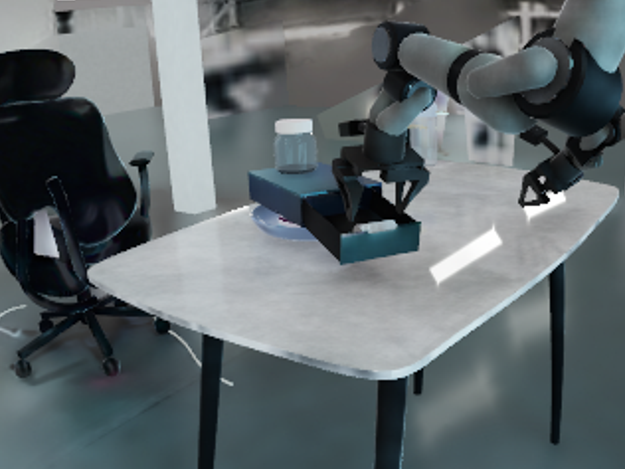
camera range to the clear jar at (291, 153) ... 4 ft.
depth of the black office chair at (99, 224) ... 7 ft.
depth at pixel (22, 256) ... 7 ft.
